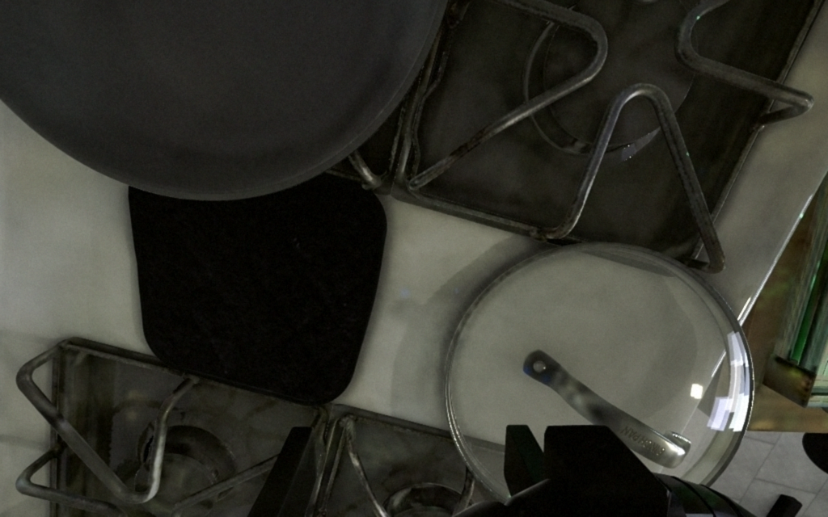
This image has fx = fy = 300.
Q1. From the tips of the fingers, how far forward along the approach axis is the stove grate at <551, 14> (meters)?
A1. 0.076 meters

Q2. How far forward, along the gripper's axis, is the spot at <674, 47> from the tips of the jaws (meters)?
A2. 0.078 meters

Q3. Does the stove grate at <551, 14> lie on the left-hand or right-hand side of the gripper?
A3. right

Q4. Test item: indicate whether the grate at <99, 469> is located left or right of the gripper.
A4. left

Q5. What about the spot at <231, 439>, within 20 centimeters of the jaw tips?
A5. no

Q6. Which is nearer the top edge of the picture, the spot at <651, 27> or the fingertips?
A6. the spot at <651, 27>

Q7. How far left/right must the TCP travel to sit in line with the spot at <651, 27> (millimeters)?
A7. right: 135 millimeters

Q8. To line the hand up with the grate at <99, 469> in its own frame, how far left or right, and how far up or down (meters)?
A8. left: 0.228 meters, down: 0.105 meters

